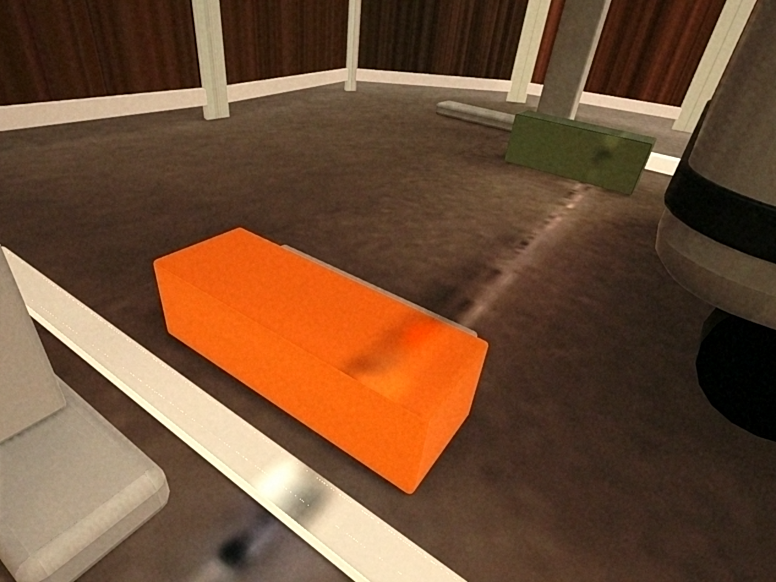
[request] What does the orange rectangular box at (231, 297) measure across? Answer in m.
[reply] 0.105 m
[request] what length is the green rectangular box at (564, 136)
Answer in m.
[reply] 0.241 m
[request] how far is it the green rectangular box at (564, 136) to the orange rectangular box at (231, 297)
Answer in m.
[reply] 0.718 m
